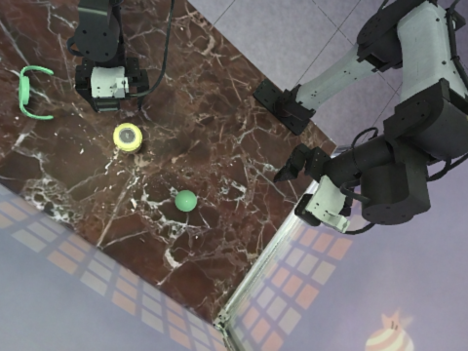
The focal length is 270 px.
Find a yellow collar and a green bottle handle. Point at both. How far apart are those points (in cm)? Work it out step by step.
Yellow collar: pixel (136, 128), depth ~ 62.0 cm
Green bottle handle: pixel (25, 95), depth ~ 62.8 cm
Offset in the image plane ~ 26.9 cm
Depth offset = 62.8 - 62.0 = 0.8 cm
Total distance = sqrt(offset in the image plane**2 + depth offset**2) = sqrt(26.9**2 + 0.8**2) = 26.9 cm
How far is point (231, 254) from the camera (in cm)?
81.5
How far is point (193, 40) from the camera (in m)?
0.783
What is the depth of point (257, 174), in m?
0.835
